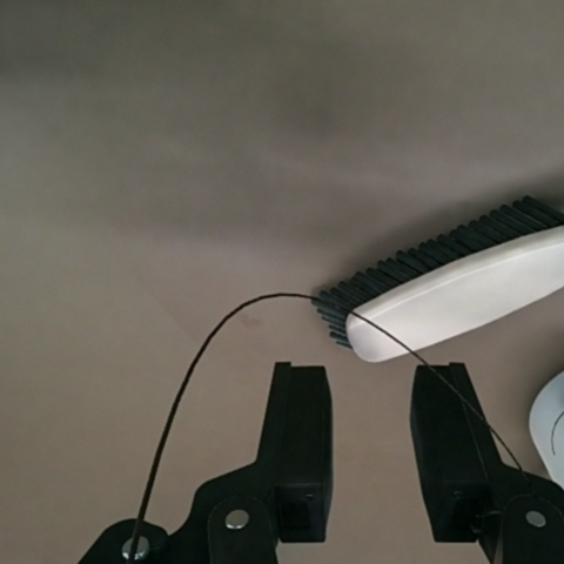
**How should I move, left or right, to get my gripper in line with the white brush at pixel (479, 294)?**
The answer is right.

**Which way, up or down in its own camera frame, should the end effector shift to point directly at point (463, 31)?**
Should be up.

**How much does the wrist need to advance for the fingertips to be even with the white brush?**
The white brush is 9.3 centimeters ahead.

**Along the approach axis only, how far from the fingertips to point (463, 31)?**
About 13.8 centimeters, forward only.

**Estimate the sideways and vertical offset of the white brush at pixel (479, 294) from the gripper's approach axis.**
The gripper should go 5.8 centimeters right and 1.6 centimeters down.

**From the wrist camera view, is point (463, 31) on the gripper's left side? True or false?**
false

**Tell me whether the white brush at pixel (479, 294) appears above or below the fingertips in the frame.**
In the frame, the white brush at pixel (479, 294) is above the fingertips.

